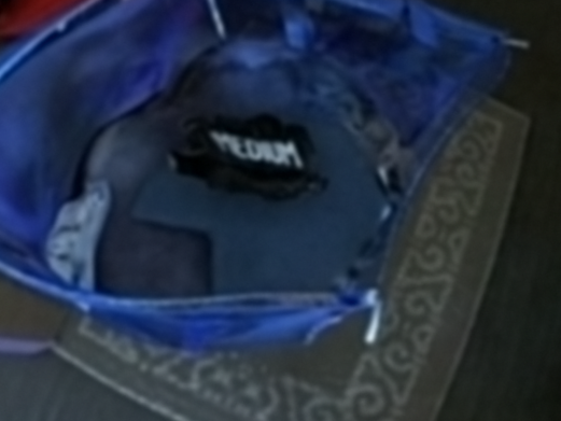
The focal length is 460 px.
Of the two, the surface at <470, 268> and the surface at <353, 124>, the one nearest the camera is the surface at <353, 124>.
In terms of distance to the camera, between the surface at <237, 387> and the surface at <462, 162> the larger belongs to the surface at <462, 162>.
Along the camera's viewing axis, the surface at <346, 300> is 24.3 cm out.
